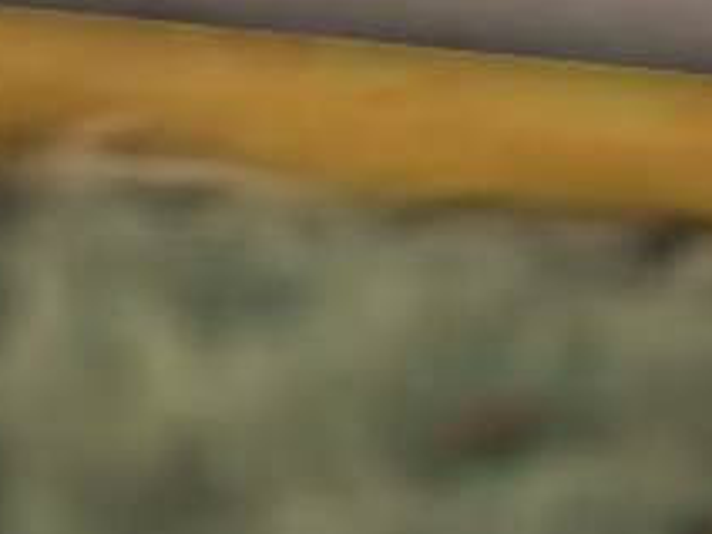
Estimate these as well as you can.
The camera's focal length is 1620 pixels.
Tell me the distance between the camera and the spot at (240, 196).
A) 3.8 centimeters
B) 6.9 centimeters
B
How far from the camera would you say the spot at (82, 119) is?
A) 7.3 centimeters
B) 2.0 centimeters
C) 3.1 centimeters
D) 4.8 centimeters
A
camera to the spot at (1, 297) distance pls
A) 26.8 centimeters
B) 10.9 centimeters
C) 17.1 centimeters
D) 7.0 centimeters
D
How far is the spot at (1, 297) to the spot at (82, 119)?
0.9 centimeters
